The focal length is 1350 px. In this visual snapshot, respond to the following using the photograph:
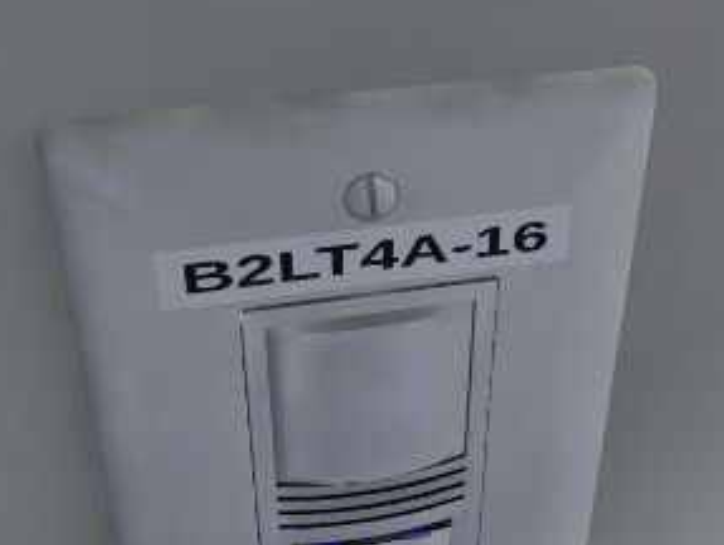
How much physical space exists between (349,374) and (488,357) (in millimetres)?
20

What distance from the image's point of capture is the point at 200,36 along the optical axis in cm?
15.6

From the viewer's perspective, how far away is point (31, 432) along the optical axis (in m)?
0.186

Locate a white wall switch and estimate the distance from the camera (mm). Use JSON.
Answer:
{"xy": [430, 263], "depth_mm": 175}

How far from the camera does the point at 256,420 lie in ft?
0.606

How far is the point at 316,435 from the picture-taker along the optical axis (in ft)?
0.615

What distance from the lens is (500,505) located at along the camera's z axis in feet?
0.679

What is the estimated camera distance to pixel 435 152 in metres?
0.165

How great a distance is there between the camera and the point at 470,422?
19.4 cm

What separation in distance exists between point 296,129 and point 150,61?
1.8 centimetres

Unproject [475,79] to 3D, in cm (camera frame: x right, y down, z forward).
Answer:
(1.4, -2.3, 16.6)

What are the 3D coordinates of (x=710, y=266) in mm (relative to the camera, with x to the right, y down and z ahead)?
(50, -1, 193)

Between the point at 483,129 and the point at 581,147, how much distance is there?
13 mm

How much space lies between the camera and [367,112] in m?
0.163
